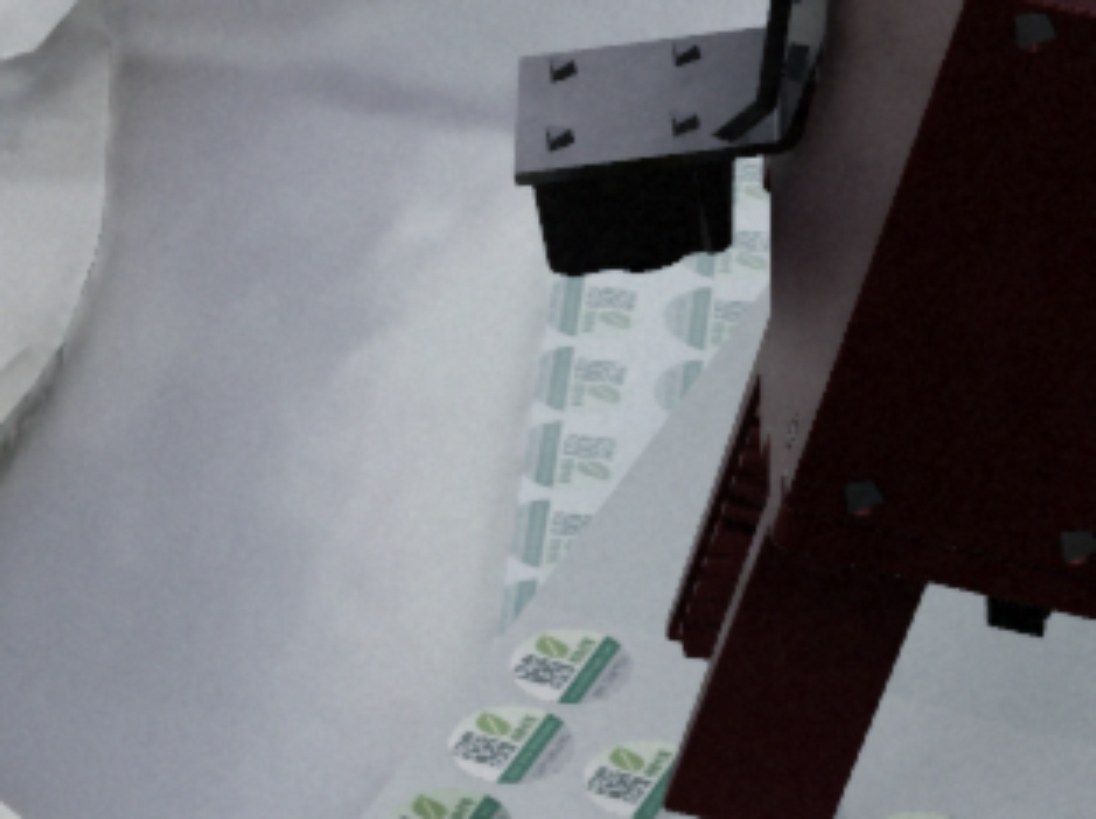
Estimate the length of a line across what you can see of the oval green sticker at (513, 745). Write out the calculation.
Actual span ~ 1.9 cm
Endpoints: (449, 745), (574, 745)
Span in pixels = 574 - 449 = 125 px
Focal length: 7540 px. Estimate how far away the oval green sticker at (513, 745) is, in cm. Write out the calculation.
Distance from the camera = focal length * actual span / span in pixels = 7540 * 1.9 / 125 = 114.6 cm
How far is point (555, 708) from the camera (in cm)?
111.1
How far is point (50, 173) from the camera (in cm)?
126.6
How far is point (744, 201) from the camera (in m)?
1.26
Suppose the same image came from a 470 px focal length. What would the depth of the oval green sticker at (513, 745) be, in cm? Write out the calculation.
Distance from the camera = focal length * actual span / span in pixels = 470 * 1.9 / 125 = 7.1 cm
